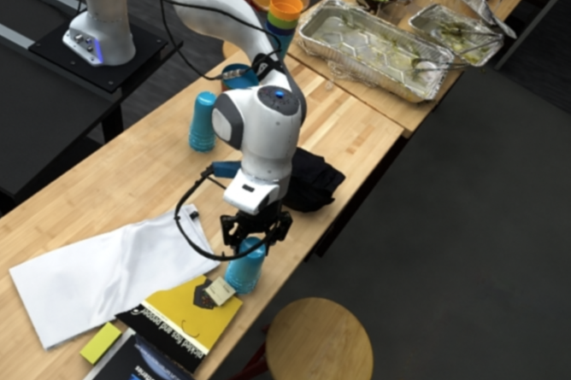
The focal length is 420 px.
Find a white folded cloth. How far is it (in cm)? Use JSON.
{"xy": [118, 266], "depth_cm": 90.9}
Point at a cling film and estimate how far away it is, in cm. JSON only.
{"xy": [333, 67], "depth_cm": 142.0}
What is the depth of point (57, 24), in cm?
142.3
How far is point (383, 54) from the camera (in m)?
1.528
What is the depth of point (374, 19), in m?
1.550
